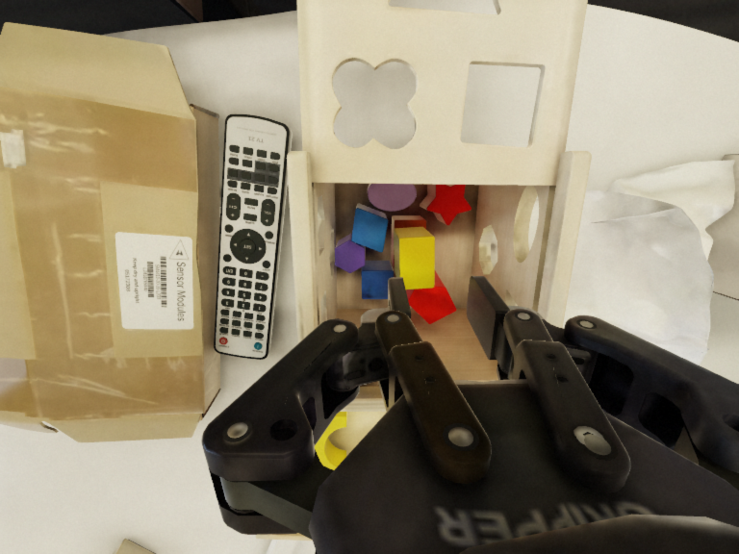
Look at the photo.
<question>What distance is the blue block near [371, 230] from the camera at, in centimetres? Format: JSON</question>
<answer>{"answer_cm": 26.2}</answer>
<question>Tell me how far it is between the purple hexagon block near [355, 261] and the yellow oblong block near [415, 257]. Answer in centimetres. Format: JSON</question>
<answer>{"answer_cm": 5.6}</answer>
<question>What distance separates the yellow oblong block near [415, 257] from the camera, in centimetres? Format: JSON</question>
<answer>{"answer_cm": 23.6}</answer>
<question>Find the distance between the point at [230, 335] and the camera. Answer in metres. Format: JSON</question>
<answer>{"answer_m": 0.316}</answer>
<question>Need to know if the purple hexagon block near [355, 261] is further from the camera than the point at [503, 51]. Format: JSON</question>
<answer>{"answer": true}</answer>
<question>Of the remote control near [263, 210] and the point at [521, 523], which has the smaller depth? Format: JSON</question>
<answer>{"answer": "point at [521, 523]"}</answer>
